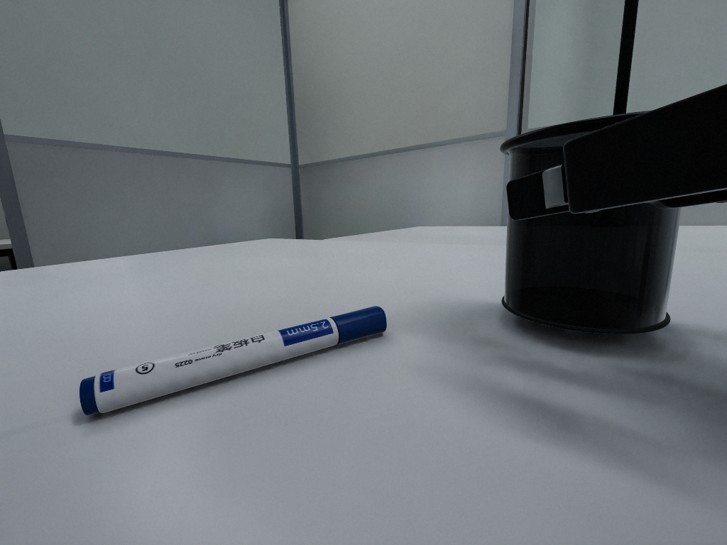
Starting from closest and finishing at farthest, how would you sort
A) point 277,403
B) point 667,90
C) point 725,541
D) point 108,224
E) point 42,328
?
point 725,541 < point 277,403 < point 42,328 < point 667,90 < point 108,224

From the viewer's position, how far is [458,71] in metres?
1.106

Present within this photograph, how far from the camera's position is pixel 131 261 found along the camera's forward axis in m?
0.567

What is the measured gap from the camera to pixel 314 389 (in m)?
0.136

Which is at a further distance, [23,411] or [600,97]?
[600,97]

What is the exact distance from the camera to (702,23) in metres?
0.792

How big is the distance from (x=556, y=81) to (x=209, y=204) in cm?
129.2

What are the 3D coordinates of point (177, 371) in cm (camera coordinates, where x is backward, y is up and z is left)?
(-13.4, -4.2, 7.9)

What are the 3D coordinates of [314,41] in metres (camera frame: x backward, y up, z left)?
(-1.405, 1.030, 0.217)

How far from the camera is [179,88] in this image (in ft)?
3.769

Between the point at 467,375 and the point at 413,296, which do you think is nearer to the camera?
the point at 467,375

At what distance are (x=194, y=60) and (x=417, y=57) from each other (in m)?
0.832

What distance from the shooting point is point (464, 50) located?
1082 mm

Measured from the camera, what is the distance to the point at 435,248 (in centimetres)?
57.2

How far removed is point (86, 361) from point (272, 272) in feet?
0.797

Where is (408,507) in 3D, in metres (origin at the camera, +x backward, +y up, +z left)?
(-0.081, -0.061, -0.012)

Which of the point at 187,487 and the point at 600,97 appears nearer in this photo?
the point at 187,487

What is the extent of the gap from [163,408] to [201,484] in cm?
5.1

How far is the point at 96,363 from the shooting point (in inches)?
6.70

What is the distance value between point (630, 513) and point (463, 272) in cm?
29.2

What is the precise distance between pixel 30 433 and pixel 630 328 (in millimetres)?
258

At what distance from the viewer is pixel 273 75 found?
1446mm

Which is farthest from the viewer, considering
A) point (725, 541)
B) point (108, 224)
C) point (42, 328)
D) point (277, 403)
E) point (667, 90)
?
point (108, 224)
